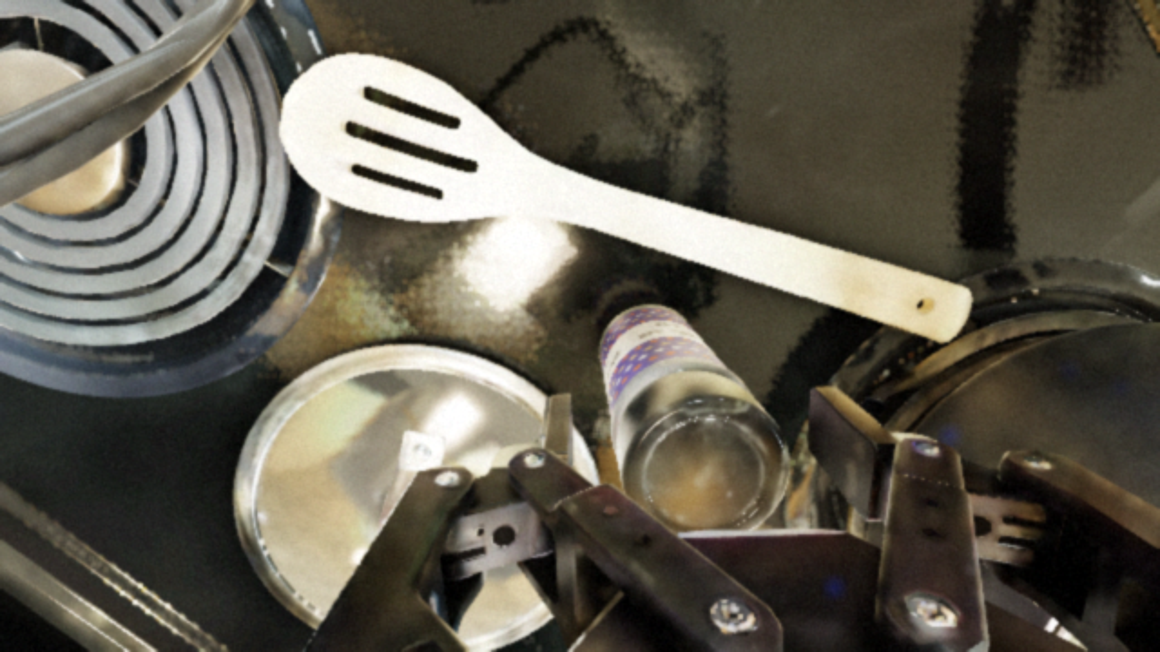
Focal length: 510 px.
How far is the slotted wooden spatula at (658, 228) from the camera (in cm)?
21.5
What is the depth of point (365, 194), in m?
0.211
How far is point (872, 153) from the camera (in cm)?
21.9
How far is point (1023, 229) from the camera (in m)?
0.228
